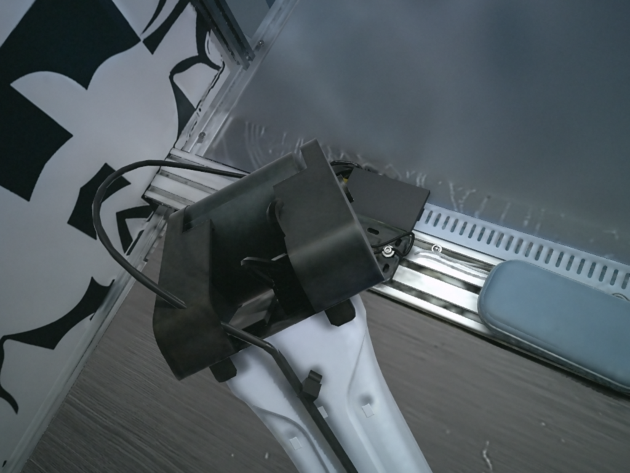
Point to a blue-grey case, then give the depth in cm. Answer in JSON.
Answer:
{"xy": [579, 315], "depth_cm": 49.2}

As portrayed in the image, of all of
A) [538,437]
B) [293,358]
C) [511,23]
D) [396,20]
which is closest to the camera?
[293,358]

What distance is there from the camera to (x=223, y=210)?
0.835 feet

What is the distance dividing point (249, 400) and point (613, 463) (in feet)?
1.429

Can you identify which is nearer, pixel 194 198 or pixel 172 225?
pixel 172 225

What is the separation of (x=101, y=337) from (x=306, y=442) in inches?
23.56

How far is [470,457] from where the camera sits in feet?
1.671

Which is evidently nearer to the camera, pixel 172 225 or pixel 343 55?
pixel 172 225

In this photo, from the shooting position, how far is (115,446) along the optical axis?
63.0cm

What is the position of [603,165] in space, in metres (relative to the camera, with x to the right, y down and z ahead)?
(0.337, -0.082, 0.586)

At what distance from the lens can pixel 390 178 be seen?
65.5cm

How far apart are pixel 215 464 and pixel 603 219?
0.524m

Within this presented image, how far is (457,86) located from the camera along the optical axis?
2.265ft

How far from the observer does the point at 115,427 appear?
0.641 meters

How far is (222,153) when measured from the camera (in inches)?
30.29

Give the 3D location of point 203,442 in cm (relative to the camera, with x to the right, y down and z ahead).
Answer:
(-13.3, 24.6, 59.8)

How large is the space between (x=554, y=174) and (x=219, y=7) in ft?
1.737

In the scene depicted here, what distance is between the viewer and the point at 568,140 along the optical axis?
61.1 cm
